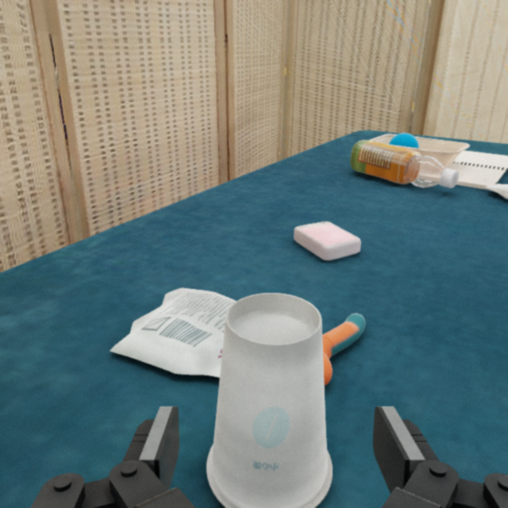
Operator: What lateral offset separates the white container at pixel (x=282, y=394) from the gripper's fingertips?
Robot: 5 millimetres to the right
Operator: Suppose you drive the end effector forward by 45 millimetres. Would you still come up short of the white container at pixel (x=282, y=394)?
a: No
b: Yes
Robot: a
Operator: Aligning with the point at (x=239, y=322). Lateral correction? Vertical correction?
a: 17 millimetres to the left; 21 millimetres down
b: 17 millimetres to the left; 21 millimetres up
Robot: b
Operator: if the hand moves 400 millimetres straight ahead, does it still fall short of the orange bent stick at pixel (x=353, y=327)
a: Yes
b: No
Robot: b
Operator: How far must the fingertips go to be at the point at (x=374, y=248)?
a: 631 millimetres
b: 931 millimetres
c: 290 millimetres
d: 428 millimetres
Robot: d
Operator: Vertically, in the tool's frame, how far is it from the tool tip's line to the point at (x=229, y=236)?
Robot: 12 millimetres up
Operator: How far must the jaws travel forward to reach the level of the point at (x=239, y=322)?
a: 93 millimetres
b: 44 millimetres
c: 64 millimetres
d: 134 millimetres
Robot: c
Operator: Where is the orange bent stick at pixel (x=353, y=327) left-right relative to the gripper fingers, and how far?
a: 77 millimetres to the right
b: 77 millimetres to the left
Robot: a
